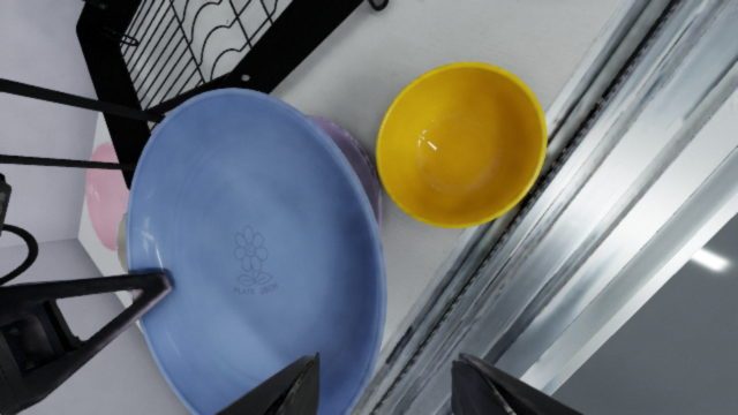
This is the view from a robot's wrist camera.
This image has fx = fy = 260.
<question>Find the depth of the yellow bowl at x=452, y=174. Measure in metres. No need to be exact.</question>
<answer>~0.23 m</answer>
<question>From the camera's point of view, is the blue plate at x=299, y=244 more than 0.27 m away?</question>
<answer>No</answer>
<question>Tell me how far into the scene the spot at pixel x=468, y=68 sits, measured from the camera. Measure in metres. No need to be exact.</question>
<answer>~0.17 m</answer>
<question>When you look at this photo, can you tell me which of the two, the spot at pixel x=323, y=84 or the spot at pixel x=459, y=223, is positioned farther away from the camera that took it?</question>
<answer>The spot at pixel x=323, y=84</answer>
<question>In three-dimensional space, how far apart are the yellow bowl at x=452, y=174 and the blue plate at x=299, y=244, in metres? No need to be exact.</question>
<answer>~0.15 m</answer>
<question>Between the spot at pixel x=246, y=20 and the spot at pixel x=260, y=287, which is at greater depth?</question>
<answer>The spot at pixel x=246, y=20</answer>
<question>Find the distance between the spot at pixel x=384, y=406 and the camera. Measure in metres. No need to be exact.</question>
<answer>~0.27 m</answer>
